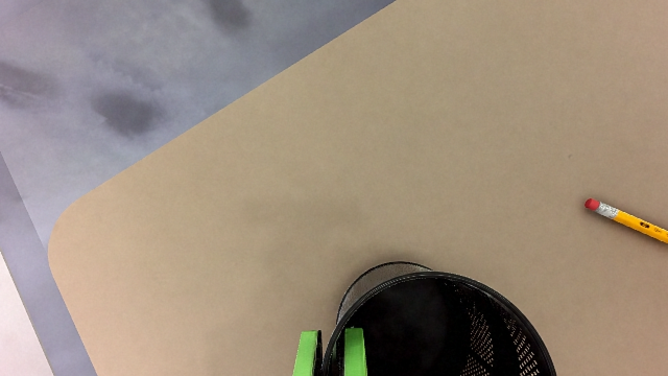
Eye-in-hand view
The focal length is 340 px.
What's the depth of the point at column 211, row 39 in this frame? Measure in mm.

1276 mm

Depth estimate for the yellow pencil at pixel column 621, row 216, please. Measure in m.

0.219 m

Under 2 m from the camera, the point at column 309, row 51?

Yes

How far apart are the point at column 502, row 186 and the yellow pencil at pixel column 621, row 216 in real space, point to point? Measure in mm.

74 mm

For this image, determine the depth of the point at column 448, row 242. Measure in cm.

23.0 cm

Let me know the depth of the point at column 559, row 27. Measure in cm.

25.2 cm

